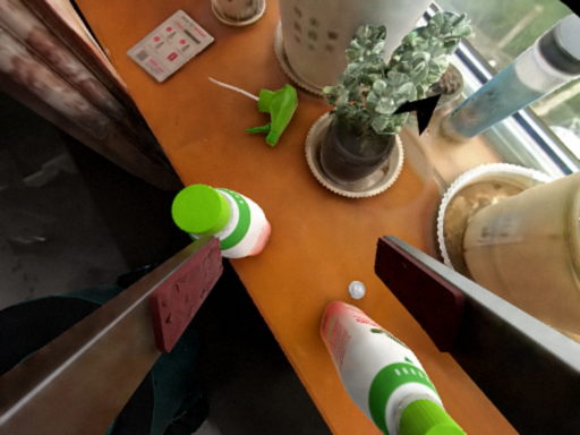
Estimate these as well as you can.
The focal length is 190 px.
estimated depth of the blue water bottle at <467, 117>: 30cm
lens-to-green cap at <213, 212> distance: 11cm
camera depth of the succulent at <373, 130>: 29cm
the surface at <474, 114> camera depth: 29cm
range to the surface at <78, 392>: 3cm
